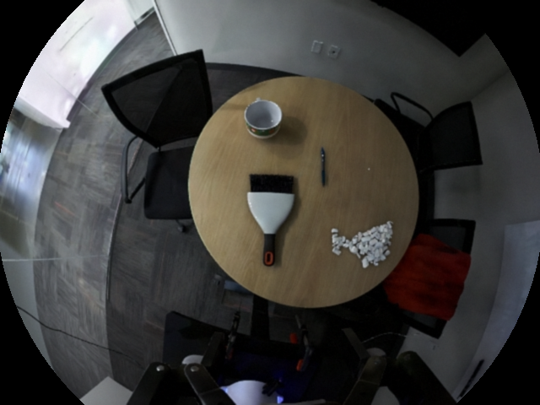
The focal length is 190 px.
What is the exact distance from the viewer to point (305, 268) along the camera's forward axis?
0.57 m

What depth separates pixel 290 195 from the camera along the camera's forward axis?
1.900 ft

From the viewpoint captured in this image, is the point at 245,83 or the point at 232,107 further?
the point at 245,83

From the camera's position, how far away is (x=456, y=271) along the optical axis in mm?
398

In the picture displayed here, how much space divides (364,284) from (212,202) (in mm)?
597

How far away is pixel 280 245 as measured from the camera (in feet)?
1.90

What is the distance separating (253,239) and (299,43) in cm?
145.8

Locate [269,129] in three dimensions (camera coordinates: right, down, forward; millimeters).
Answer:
(-1, -223, 550)

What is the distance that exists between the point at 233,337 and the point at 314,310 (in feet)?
3.46

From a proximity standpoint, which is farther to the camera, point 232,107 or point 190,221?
point 190,221

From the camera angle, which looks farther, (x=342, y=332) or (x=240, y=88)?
(x=240, y=88)

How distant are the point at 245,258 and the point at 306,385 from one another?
0.47 meters

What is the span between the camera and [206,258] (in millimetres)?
1253

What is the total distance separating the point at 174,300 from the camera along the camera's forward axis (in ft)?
3.88

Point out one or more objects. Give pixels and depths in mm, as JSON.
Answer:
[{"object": "mug", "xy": [259, 116], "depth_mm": 631}, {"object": "red cloth", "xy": [436, 274], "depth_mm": 454}, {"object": "chair", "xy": [185, 99], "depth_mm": 630}]

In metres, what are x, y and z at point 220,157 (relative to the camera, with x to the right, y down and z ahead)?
(-0.168, -0.154, 0.617)

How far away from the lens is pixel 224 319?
1183 millimetres

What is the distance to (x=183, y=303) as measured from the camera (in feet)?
3.89
